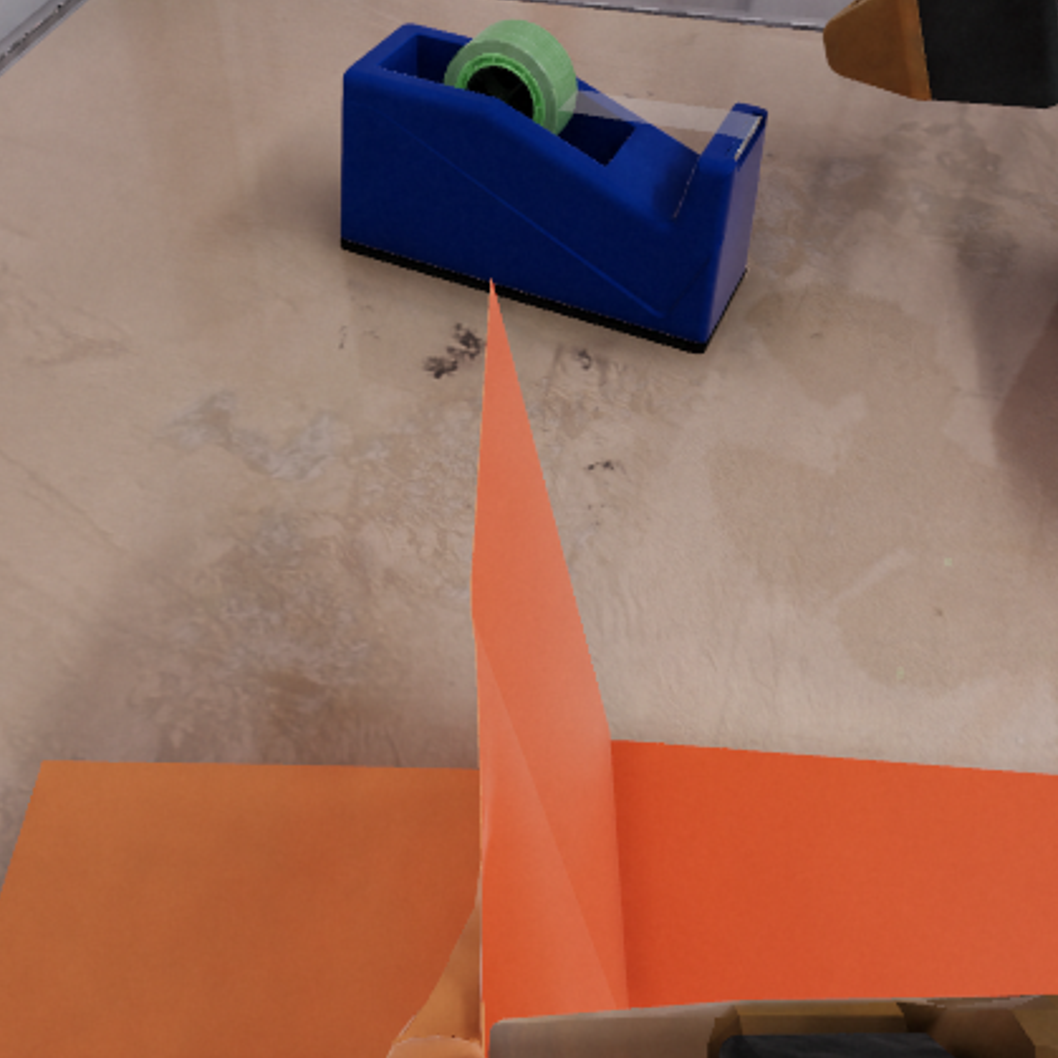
Input: The blue tape dispenser — how long is it, in cm?
Output: roughly 15.2 cm
Input: Please report the distance between the lens and the blue tape dispenser. I need it in cm.
Output: roughly 35.0 cm
Input: how wide the blue tape dispenser is, in cm?
Output: roughly 8.1 cm
